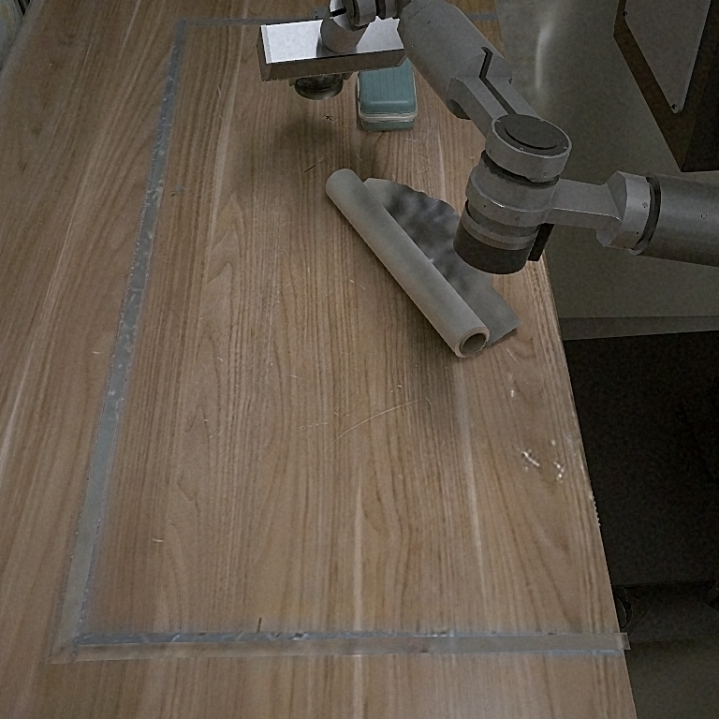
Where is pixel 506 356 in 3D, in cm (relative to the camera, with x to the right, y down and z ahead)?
(15.5, -0.3, 104.0)

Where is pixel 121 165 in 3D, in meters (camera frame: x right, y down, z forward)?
(-0.308, -0.251, 1.279)

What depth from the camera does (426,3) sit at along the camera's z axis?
0.849 meters

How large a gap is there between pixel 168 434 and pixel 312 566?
210mm

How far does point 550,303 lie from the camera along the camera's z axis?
3.587ft

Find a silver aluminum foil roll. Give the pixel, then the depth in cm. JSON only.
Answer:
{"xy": [410, 256], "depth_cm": 108.7}

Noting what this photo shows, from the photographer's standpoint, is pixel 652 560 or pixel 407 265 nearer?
pixel 407 265

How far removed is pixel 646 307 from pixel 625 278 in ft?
0.361

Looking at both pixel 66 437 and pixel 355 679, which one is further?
pixel 66 437

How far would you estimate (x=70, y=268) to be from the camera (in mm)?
1144

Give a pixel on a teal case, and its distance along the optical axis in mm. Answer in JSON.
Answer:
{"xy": [390, 121], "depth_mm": 1304}

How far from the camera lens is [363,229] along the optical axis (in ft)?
3.740

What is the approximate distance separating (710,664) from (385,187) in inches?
42.33

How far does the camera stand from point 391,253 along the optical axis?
3.609 ft

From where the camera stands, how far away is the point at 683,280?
2.218 metres

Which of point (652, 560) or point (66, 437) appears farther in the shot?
point (652, 560)

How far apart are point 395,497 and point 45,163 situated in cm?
68.8

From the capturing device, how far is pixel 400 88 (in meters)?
1.306

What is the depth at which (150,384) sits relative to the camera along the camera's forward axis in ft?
3.347
